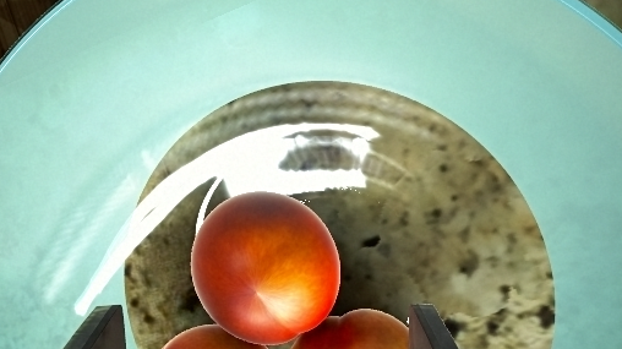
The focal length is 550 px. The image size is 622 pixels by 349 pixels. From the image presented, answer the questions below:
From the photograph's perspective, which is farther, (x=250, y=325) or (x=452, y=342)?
(x=250, y=325)

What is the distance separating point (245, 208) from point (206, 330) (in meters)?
0.061

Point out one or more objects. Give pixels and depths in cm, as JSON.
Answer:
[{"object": "red fruit", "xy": [249, 247], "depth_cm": 22.0}]

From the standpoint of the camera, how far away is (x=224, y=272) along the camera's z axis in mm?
221

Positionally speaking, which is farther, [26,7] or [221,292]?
[26,7]

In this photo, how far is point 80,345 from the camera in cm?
13.9

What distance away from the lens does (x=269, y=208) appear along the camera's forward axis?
0.757 ft

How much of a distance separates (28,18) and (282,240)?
1.357 metres

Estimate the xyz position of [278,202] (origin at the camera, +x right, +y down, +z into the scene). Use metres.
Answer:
(-0.014, 0.012, 0.235)

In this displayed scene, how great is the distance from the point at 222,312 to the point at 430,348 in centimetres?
10.9

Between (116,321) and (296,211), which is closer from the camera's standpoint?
(116,321)

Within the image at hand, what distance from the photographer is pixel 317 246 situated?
22.8 centimetres

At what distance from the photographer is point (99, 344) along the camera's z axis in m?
0.144

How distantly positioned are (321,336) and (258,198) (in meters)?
0.065

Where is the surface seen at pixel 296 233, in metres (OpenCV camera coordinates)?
(-0.006, 0.024, 0.226)

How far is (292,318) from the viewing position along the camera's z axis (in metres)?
0.224

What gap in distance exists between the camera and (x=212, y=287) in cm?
22.5

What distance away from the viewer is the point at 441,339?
0.145 m
